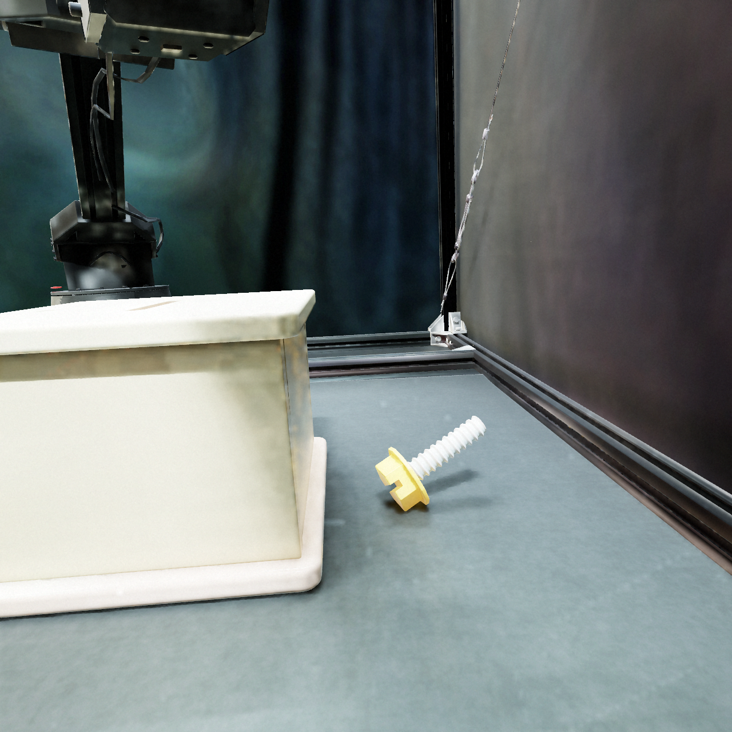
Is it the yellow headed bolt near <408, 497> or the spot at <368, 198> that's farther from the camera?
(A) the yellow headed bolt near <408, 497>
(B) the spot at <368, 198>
(B)
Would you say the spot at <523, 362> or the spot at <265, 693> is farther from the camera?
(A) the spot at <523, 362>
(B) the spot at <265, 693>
(A)
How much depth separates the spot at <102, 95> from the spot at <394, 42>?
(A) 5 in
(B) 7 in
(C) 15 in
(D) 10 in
(D)
